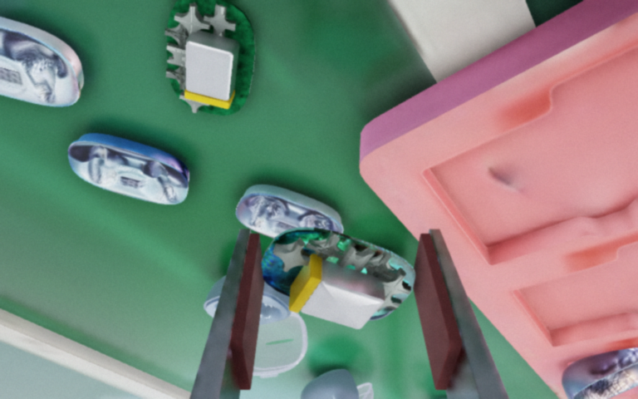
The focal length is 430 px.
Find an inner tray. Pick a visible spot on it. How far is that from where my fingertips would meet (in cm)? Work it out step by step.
Where the fingertips would meet: at (339, 257), depth ≈ 14.9 cm
Inner tray: at (121, 172), depth ≈ 22.3 cm
Ahead = object depth − fingertip depth = 22.3 − 14.9 = 7.4 cm
Right of the fingertips ≈ -10.8 cm
Down from the fingertips ≈ -3.4 cm
Distance = √(ahead² + right² + down²) = √(7.4² + (-10.8)² + (-3.4)²) = 13.5 cm
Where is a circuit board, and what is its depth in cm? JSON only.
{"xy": [348, 295], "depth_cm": 13.9}
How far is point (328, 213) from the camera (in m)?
0.235
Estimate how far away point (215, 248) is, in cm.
28.4
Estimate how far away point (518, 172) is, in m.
0.185
